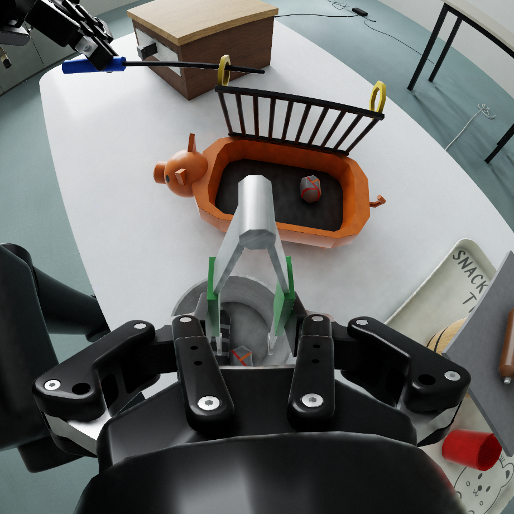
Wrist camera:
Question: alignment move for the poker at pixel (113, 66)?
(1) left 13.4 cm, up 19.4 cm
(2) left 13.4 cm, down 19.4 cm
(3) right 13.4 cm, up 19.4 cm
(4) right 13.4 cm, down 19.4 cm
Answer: (1) left 13.4 cm, up 19.4 cm

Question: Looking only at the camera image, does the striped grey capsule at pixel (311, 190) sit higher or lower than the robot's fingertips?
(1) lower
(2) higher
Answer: (2) higher

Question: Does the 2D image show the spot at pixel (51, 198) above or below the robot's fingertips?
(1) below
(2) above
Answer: (2) above

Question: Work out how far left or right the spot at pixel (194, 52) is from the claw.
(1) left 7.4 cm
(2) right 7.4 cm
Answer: (1) left 7.4 cm

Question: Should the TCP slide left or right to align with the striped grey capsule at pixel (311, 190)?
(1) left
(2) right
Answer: (2) right

